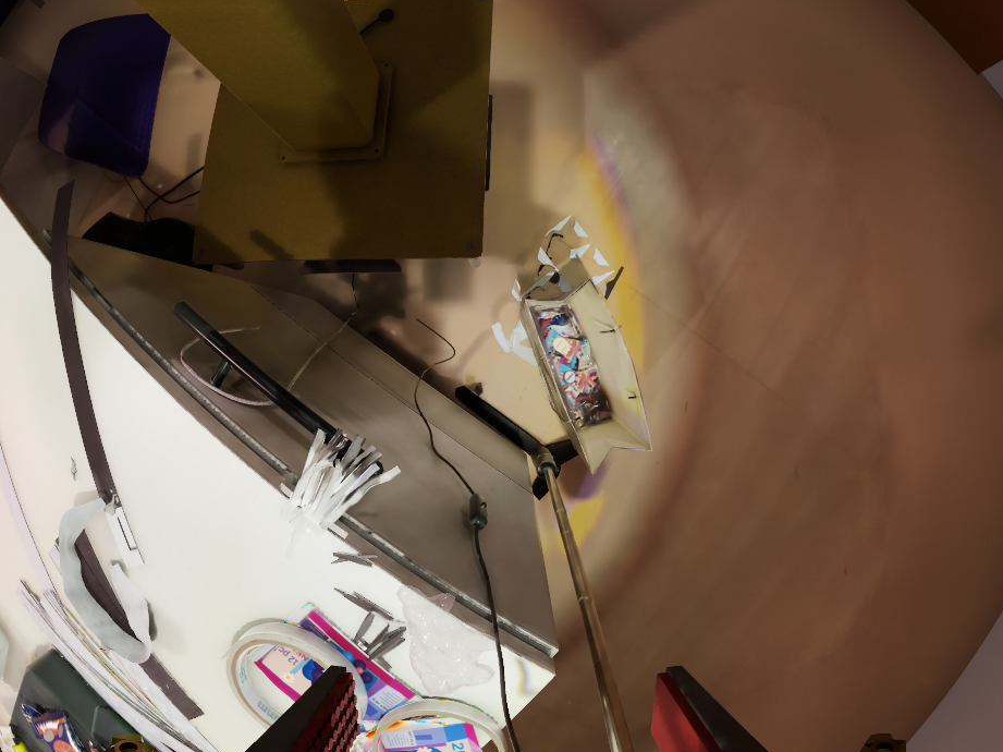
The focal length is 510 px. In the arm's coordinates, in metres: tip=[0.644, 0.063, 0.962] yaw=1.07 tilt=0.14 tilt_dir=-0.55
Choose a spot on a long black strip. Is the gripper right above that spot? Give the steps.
Long black strip: at (105, 494)
Going straight down, the gripper lands at: (508, 406)
Error right in the picture ≈ -0.272 m
Error up in the picture ≈ 0.009 m (as if seen from straight overhead; perspective puts the point's pixel below the landing spot)
Picture right, in the arm's axes = (cos(yaw), sin(yaw)) = (cos(1.07), sin(1.07)) = (0.480, 0.877)
Picture up, in the arm's axes = (-sin(yaw), cos(yaw)) = (-0.877, 0.480)
Move = error right * picture right + error up * picture up = -0.272 * (0.480, 0.877) + 0.009 * (-0.877, 0.480) = (-0.138, -0.234) m
New position = tip + move = (0.644, 0.063) + (-0.138, -0.234) = (0.506, -0.171) m
Distance to move = sqrt((-0.138)^2 + (-0.234)^2) = 0.272 m
Lined up (within 0.02 m)? 0.272 >= 0.02, so no
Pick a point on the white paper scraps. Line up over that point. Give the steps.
White paper scraps: at (326, 494)
Going straight down, the gripper lands at: (508, 406)
Error right in the picture ≈ -0.099 m
Error up in the picture ≈ 0.025 m (as if seen from straight overhead; perspective puts the point's pixel below the landing spot)
Picture right, in the arm's axes = (cos(yaw), sin(yaw)) = (cos(1.07), sin(1.07)) = (0.480, 0.877)
Picture up, in the arm's axes = (-sin(yaw), cos(yaw)) = (-0.877, 0.480)
Move = error right * picture right + error up * picture up = -0.099 * (0.480, 0.877) + 0.025 * (-0.877, 0.480) = (-0.069, -0.075) m
New position = tip + move = (0.644, 0.063) + (-0.069, -0.075) = (0.575, -0.012) m
Distance to move = sqrt((-0.069)^2 + (-0.075)^2) = 0.102 m
Lined up to begin with (within 0.02 m)? 0.102 >= 0.02, so no
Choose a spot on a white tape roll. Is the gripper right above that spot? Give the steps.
White tape roll: at (461, 715)
Going straight down, the gripper lands at: (508, 406)
Error right in the picture ≈ -0.028 m
Error up in the picture ≈ -0.110 m
Picture right, in the arm's axes = (cos(yaw), sin(yaw)) = (cos(1.07), sin(1.07)) = (0.480, 0.877)
Picture up, in the arm's axes = (-sin(yaw), cos(yaw)) = (-0.877, 0.480)
Move = error right * picture right + error up * picture up = -0.028 * (0.480, 0.877) + (-0.110) * (-0.877, 0.480) = (0.083, -0.077) m
New position = tip + move = (0.644, 0.063) + (0.083, -0.077) = (0.727, -0.014) m
Distance to move = sqrt(0.083^2 + (-0.077)^2) = 0.113 m
Lined up (within 0.02 m)? 0.113 >= 0.02, so no
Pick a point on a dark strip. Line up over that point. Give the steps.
Dark strip: at (174, 692)
Going straight down, the gripper lands at: (508, 406)
Error right in the picture ≈ -0.244 m
Error up in the picture ≈ -0.145 m
Picture right, in the arm's axes = (cos(yaw), sin(yaw)) = (cos(1.07), sin(1.07)) = (0.480, 0.877)
Picture up, in the arm's axes = (-sin(yaw), cos(yaw)) = (-0.877, 0.480)
Move = error right * picture right + error up * picture up = -0.244 * (0.480, 0.877) + (-0.145) * (-0.877, 0.480) = (0.010, -0.284) m
New position = tip + move = (0.644, 0.063) + (0.010, -0.284) = (0.654, -0.221) m
Distance to move = sqrt(0.010^2 + (-0.284)^2) = 0.284 m
Lined up to begin with (within 0.02 m)? 0.284 >= 0.02, so no
